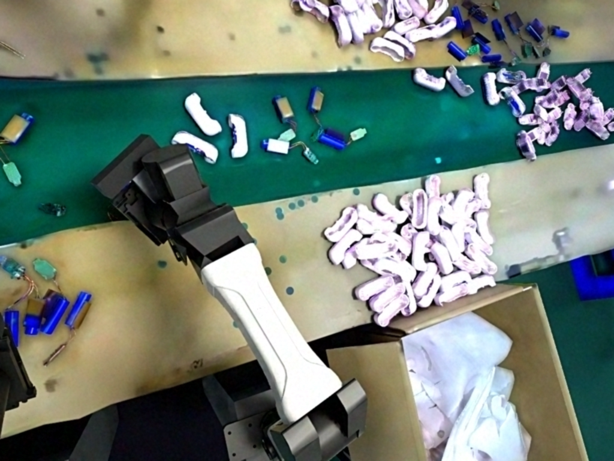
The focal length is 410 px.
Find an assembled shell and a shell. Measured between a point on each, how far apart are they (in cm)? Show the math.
Assembled shell: at (183, 137), depth ≈ 80.0 cm
Shell: at (378, 302), depth ≈ 91.1 cm
Offset across the image ≈ 53.1 cm
Depth offset = 91.1 - 80.0 = 11.1 cm
Straight-line distance = sqrt(offset across the image^2 + depth offset^2) = sqrt(53.1^2 + 11.1^2) = 54.2 cm
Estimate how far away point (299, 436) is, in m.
0.376
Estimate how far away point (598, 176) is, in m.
1.248
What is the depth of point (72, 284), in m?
0.709
